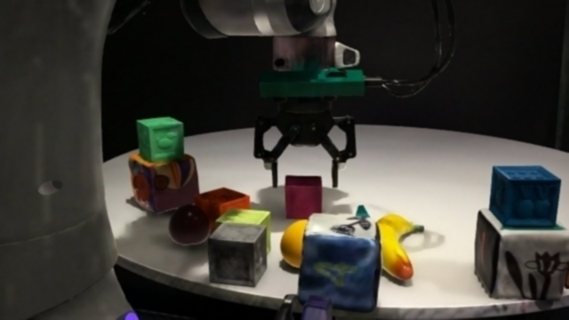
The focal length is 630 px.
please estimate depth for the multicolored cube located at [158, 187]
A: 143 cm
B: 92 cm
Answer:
B
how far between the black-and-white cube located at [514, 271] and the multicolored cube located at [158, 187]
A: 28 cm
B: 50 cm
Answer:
B
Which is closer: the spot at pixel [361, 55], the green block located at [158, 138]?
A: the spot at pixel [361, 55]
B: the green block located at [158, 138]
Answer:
B
